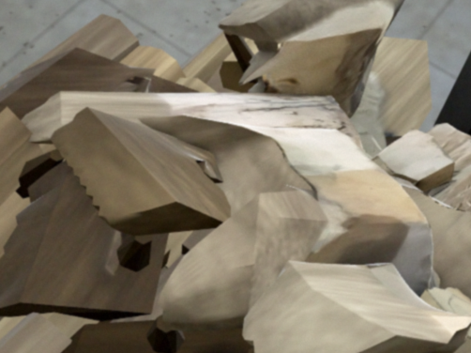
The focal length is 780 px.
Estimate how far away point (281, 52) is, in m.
1.296
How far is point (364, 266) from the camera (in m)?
0.855
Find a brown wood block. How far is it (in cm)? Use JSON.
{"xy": [165, 177], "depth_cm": 103.0}
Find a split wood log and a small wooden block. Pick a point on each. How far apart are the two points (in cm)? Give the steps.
Split wood log: pixel (347, 24), depth ~ 127.0 cm
Small wooden block: pixel (409, 153), depth ~ 118.1 cm
Offset across the image ~ 22.2 cm
Depth offset = 127.0 - 118.1 = 8.9 cm
Straight-line distance = sqrt(offset across the image**2 + depth offset**2) = sqrt(22.2**2 + 8.9**2) = 23.9 cm
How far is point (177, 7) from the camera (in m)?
2.305
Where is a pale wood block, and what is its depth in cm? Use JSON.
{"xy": [294, 330], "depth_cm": 77.3}
